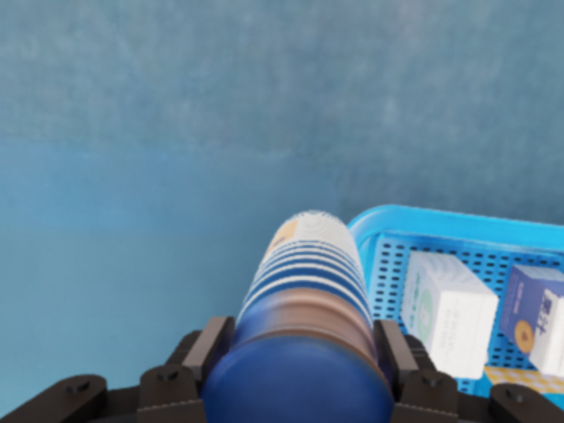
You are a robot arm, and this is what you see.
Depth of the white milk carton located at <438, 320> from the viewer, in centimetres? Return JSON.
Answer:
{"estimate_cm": 33}
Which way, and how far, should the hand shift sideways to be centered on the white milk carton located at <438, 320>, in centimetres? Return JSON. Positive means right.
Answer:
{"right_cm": 9}
